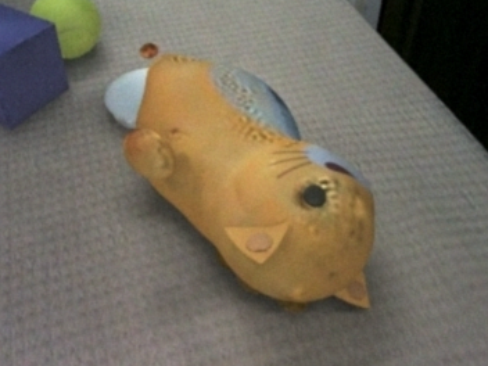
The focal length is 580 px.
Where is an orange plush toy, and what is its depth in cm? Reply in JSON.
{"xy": [262, 186], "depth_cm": 33.2}
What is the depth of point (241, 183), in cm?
34.1
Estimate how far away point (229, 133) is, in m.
0.362
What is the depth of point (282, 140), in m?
0.369
